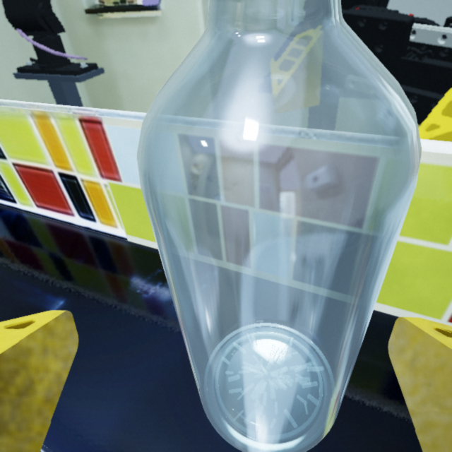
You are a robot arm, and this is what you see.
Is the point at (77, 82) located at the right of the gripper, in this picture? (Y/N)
N
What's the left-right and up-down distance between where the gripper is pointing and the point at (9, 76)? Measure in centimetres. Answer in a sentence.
Shift 13.1 cm to the left and 6.3 cm up.
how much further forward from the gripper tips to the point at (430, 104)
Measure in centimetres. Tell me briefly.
4.7 cm more.
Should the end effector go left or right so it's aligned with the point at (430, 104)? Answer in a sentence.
The answer is right.
